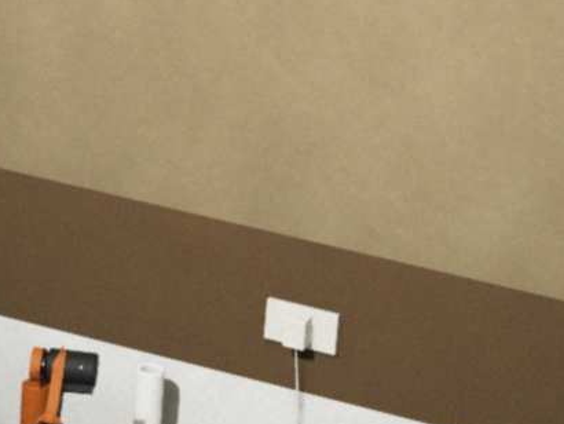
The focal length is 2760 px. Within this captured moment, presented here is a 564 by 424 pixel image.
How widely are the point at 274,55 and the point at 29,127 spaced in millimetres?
454

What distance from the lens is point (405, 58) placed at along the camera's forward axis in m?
4.13

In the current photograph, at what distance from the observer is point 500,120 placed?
4107 mm

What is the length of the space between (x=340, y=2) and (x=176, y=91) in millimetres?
322

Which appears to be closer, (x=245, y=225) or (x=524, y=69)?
(x=524, y=69)

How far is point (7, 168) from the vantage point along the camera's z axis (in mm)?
4454

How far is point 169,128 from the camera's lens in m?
4.32

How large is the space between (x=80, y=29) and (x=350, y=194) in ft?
1.63

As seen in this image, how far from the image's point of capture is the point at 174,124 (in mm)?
4312

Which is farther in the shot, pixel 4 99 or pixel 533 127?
pixel 4 99

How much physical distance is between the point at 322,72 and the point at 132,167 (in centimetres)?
37.6

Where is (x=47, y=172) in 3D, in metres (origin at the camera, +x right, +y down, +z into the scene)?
(-0.376, -0.063, 4.429)

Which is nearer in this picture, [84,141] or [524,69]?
[524,69]

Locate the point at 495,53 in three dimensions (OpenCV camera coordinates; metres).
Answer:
(0.314, -0.234, 4.070)

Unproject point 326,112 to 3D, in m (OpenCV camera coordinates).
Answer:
(0.068, -0.152, 4.207)

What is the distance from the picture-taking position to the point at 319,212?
427.4cm

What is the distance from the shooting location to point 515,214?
4.15 meters

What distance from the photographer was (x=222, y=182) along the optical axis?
4.32 metres

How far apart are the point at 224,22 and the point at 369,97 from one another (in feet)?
0.82

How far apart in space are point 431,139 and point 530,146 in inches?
6.08

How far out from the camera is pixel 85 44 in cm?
431.8
